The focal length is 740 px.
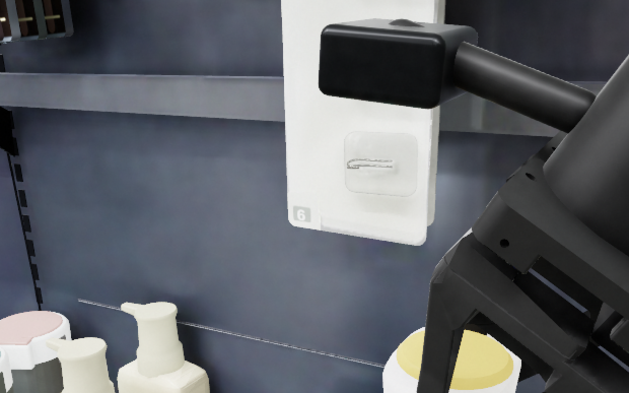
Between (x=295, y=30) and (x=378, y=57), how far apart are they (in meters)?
0.200

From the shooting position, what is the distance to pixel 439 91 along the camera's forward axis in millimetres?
230

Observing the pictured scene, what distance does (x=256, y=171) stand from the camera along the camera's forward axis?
63.0 centimetres

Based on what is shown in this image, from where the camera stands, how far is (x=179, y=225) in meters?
0.689

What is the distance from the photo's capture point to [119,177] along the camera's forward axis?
0.712 meters

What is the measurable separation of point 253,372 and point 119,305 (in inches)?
6.66

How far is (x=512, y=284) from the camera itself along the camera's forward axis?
0.206m

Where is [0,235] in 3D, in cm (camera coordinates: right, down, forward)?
(-35.4, 4.4, 82.6)

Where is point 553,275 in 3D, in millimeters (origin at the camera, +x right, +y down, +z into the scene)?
(88, 29, 271)

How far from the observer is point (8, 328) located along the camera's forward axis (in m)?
0.763

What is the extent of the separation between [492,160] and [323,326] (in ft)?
0.690

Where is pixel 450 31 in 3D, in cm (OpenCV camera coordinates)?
(4.2, -5.1, 23.6)

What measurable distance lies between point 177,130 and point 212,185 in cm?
5.8

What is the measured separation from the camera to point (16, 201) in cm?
79.7

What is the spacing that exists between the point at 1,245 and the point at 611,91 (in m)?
0.761

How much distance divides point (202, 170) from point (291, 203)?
0.726 feet

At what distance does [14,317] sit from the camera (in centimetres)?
79.2

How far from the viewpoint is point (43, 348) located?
29.29 inches
